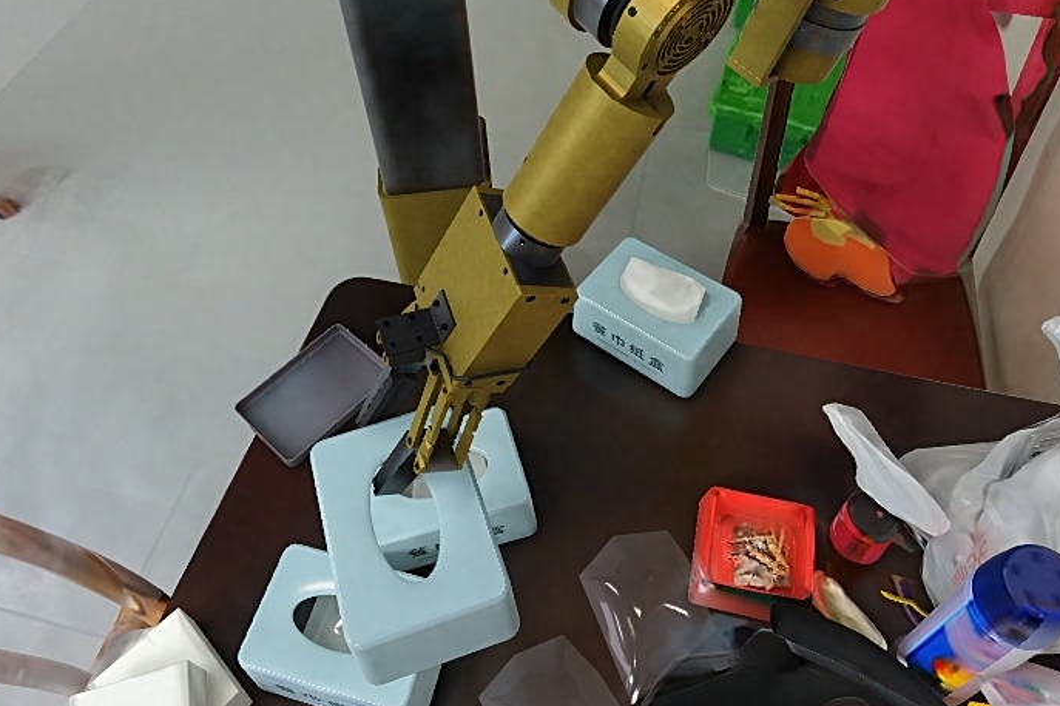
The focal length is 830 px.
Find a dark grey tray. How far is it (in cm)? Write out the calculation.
Position in the image: (306, 396)
Endpoints: (261, 439), (366, 346)
Span in pixels = sqrt((366 - 261)**2 + (439 - 346)**2) = 140 px
Physical span ~ 15.6 cm
Distance from the camera = focal length * physical span / span in pixels = 830 * 15.6 / 140 = 92.5 cm
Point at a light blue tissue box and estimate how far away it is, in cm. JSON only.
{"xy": [480, 609], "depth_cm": 52.6}
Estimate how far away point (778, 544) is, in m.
0.788
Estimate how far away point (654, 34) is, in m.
0.358
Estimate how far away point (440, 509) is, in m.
0.570
